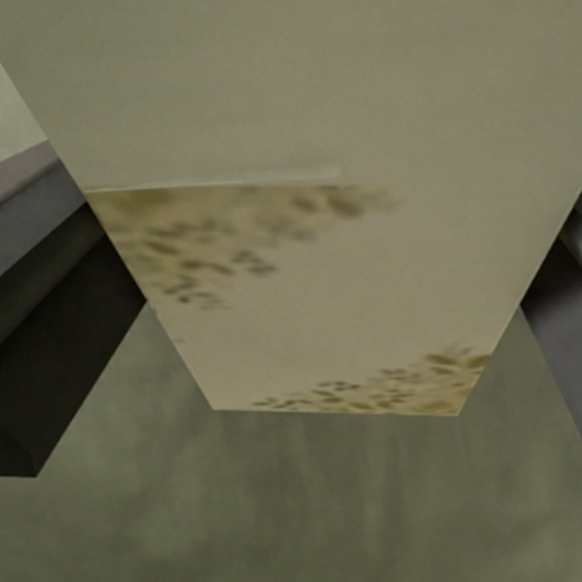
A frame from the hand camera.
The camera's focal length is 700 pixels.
Question: From the camera, how far is the white gift box located at <349, 27> in m?
Answer: 0.052 m

Question: From the camera, how far is the surface at <347, 1> in m?
Answer: 0.049 m

Question: From the camera, how far is the surface at <425, 173> in m?
Answer: 0.068 m

Question: From the camera, how far is the surface at <334, 152> in m?
Answer: 0.065 m

